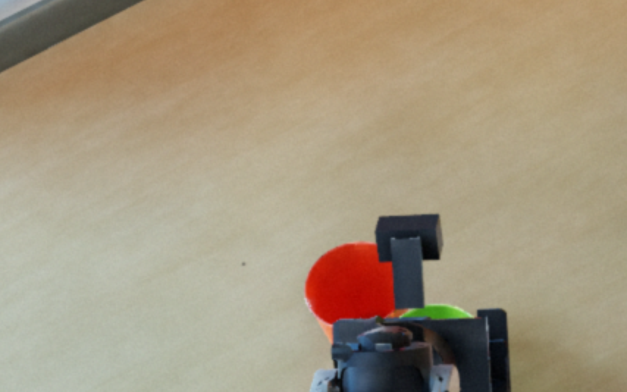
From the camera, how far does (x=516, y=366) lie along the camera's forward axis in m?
2.42

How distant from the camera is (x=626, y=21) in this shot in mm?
2582

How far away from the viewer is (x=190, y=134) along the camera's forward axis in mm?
2594

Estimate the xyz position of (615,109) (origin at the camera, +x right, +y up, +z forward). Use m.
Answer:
(0.232, 0.067, 2.536)

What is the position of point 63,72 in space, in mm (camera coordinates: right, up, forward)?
(-199, 98, 2651)

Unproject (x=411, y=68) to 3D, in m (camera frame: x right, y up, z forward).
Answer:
(0.077, 0.100, 2.593)

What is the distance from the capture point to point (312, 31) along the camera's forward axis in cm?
263.1

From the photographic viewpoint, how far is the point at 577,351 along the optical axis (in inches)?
95.25

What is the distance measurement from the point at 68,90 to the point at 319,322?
36.5cm

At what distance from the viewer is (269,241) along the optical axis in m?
2.52

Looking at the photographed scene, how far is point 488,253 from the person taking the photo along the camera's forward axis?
2.48m

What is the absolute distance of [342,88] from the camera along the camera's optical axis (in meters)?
2.59

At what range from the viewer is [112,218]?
2.56 metres

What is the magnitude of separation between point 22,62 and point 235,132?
197mm
